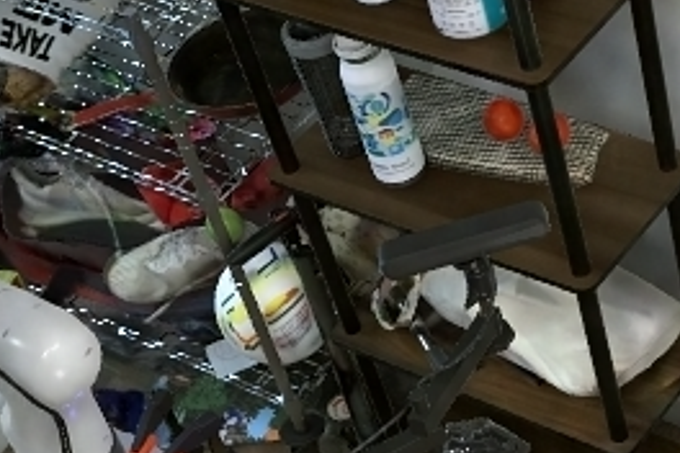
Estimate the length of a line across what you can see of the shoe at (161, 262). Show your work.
True span ~ 10.9 cm
Endpoints: (149, 241), (180, 295)
Span in the image = sqrt((180 - 149)**2 + (295 - 241)**2) = 62 px
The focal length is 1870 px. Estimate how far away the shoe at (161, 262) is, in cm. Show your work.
Distance from the camera = focal length * true span / span in the image = 1870 * 10.9 / 62 = 328.8 cm
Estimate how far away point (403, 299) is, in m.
3.058
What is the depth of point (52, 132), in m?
3.484
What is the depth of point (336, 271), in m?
2.963
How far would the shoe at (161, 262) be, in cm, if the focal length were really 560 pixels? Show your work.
Distance from the camera = focal length * true span / span in the image = 560 * 10.9 / 62 = 98.5 cm
